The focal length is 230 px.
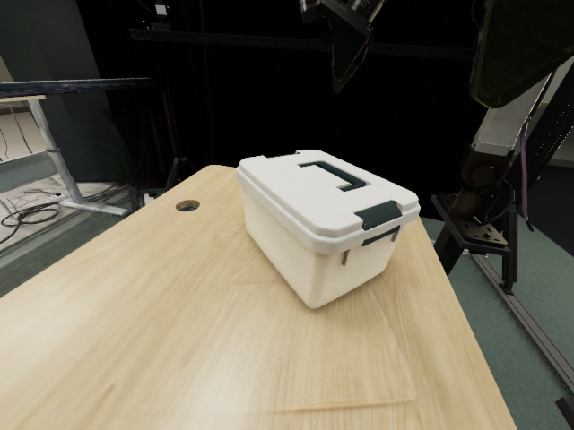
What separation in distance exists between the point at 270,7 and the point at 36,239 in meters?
1.818

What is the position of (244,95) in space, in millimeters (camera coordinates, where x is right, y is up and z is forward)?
(-270, 759, 1470)

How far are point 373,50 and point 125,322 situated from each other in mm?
1344

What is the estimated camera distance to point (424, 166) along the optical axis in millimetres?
1584

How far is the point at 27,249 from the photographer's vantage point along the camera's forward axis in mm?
1221

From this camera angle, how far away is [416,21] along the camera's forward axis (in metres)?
1.226

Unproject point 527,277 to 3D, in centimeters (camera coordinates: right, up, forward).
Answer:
(132.5, -34.3, 127.5)

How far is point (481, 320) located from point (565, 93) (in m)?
1.016

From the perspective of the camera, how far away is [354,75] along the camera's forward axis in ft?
4.576

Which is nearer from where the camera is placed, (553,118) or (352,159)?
(553,118)

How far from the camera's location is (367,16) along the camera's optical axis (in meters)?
0.416

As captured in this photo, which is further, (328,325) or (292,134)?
(292,134)

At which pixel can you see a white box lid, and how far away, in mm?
(334,193), 294 mm

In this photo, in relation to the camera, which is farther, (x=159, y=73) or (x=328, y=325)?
(x=159, y=73)

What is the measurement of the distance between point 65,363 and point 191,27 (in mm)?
1742

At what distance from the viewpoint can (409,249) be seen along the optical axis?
435mm

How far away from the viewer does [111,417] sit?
20.6 cm

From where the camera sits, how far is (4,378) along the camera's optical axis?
0.226 metres
